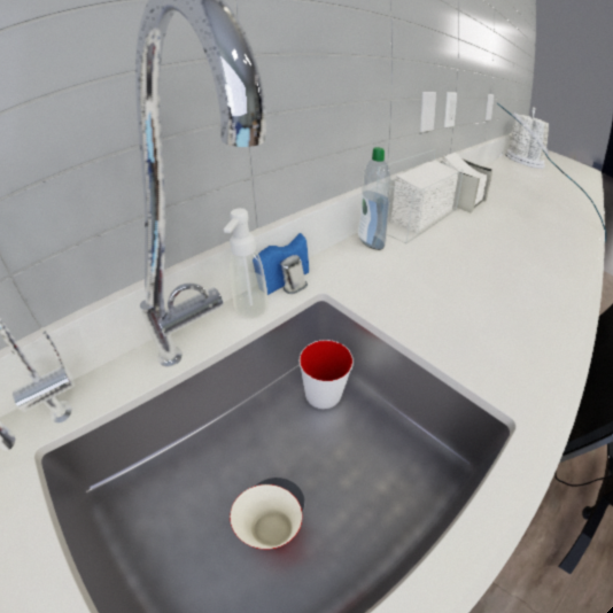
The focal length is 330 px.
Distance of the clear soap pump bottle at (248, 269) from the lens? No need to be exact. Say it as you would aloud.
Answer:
forty-nine centimetres
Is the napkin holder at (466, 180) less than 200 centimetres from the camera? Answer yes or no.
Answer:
yes
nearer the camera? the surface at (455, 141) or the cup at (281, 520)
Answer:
the cup at (281, 520)
